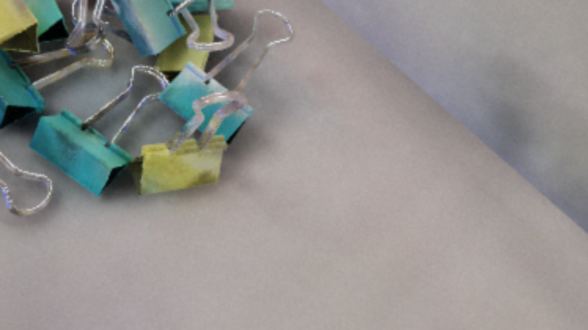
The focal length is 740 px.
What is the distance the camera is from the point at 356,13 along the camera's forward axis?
285mm

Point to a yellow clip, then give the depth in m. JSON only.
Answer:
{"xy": [0, 24], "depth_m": 0.207}

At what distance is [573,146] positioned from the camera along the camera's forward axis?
0.259m

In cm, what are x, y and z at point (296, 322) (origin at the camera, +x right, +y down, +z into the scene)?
(0.0, 4.3, 21.0)

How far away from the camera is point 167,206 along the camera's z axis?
0.704 feet

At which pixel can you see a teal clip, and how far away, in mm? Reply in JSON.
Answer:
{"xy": [173, 95], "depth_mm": 224}

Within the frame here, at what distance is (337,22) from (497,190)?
0.278 ft

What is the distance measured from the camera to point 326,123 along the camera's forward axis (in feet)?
0.841

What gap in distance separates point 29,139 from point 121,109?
31 millimetres

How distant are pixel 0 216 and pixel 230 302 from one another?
0.219 ft

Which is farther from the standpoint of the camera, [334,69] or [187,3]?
[334,69]

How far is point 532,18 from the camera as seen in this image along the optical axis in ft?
0.804

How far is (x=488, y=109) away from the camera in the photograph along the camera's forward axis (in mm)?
271

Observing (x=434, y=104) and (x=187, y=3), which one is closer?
(x=187, y=3)

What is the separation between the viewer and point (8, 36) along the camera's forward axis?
0.204 metres

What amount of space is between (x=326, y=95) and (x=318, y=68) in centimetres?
1.2

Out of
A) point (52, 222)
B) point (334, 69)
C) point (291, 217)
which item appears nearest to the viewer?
point (52, 222)

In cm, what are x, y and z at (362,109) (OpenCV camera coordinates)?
(2.4, -2.0, 26.7)

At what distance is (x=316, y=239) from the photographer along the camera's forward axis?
0.748 ft
